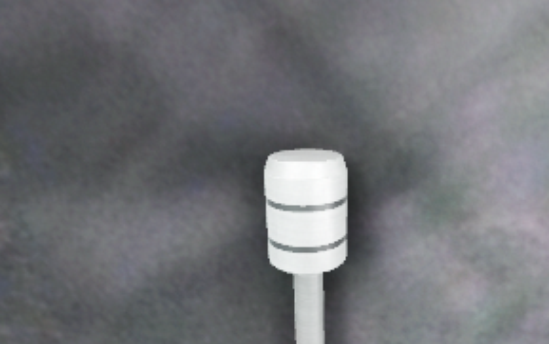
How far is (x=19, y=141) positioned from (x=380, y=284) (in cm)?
9.8

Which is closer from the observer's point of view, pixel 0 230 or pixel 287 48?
pixel 287 48

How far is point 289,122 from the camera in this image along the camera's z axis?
0.090 m

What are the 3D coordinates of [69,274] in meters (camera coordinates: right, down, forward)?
(-0.054, 0.028, 0.107)

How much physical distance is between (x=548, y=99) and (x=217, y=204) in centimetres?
8.4

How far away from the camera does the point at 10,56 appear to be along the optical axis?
9.8 centimetres

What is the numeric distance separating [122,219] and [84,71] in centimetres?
3.7

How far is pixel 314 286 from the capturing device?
83mm

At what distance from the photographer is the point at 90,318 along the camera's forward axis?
109 mm

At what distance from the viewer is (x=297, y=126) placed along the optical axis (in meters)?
0.090

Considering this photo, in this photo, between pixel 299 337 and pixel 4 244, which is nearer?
pixel 299 337

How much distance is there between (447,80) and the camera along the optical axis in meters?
0.082

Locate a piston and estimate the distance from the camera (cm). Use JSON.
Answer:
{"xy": [293, 221], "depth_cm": 7.4}

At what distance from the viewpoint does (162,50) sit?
0.300 feet

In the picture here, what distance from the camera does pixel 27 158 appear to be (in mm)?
102

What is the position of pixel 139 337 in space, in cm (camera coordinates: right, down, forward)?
(-3.7, 4.7, 10.7)

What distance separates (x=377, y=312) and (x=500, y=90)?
0.212 ft
